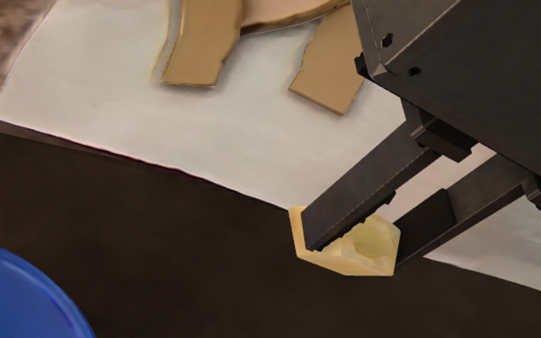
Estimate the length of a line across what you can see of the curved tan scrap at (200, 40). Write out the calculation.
True size ≈ 3.7 cm
Opposite edges: (178, 35), (232, 49)
Apparent size = sqrt((232 - 178)^2 + (49 - 35)^2) = 56 px
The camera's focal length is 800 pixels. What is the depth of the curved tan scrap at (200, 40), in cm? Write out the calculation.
Distance = focal length * true size / apparent size = 800 * 3.7 / 56 = 52.9 cm
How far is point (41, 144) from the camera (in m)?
1.292
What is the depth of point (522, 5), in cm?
23.5
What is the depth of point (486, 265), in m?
0.443
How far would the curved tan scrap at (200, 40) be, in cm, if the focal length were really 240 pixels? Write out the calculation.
Distance = focal length * true size / apparent size = 240 * 3.7 / 56 = 15.9 cm
